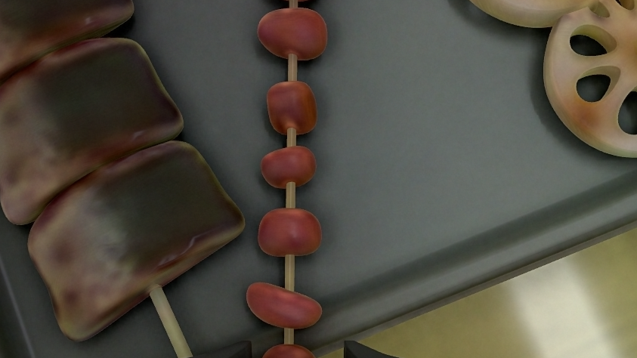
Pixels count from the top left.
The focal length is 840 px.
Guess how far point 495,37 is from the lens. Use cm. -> 23.7 cm
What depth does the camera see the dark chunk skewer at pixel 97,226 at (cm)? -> 21.7 cm
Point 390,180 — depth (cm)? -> 23.3 cm
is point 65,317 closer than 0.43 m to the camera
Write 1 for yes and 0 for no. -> 1
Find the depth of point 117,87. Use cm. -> 22.6 cm
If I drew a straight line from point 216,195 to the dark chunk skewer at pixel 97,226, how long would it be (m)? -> 0.032 m
